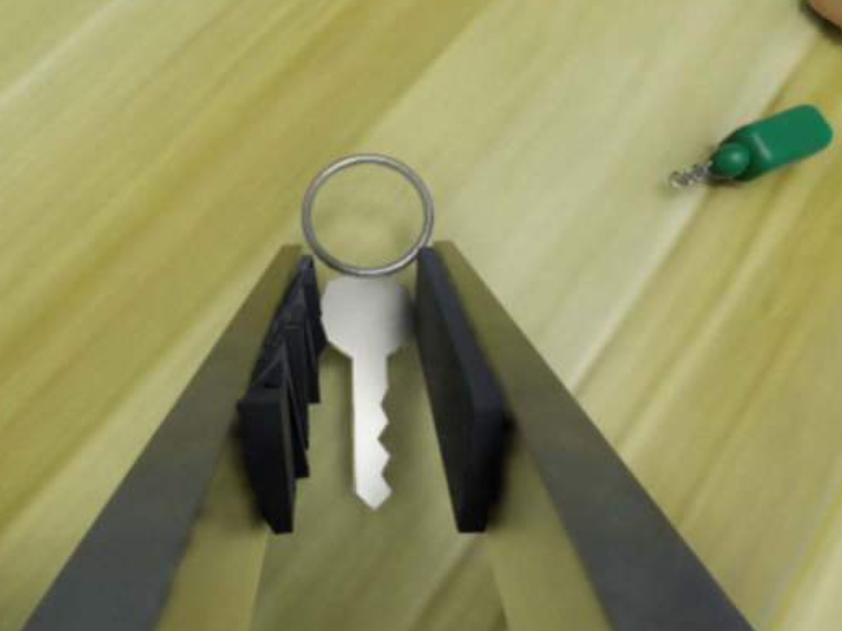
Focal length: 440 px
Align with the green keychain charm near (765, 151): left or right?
Right
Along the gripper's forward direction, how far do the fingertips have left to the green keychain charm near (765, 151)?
Around 2.8 centimeters
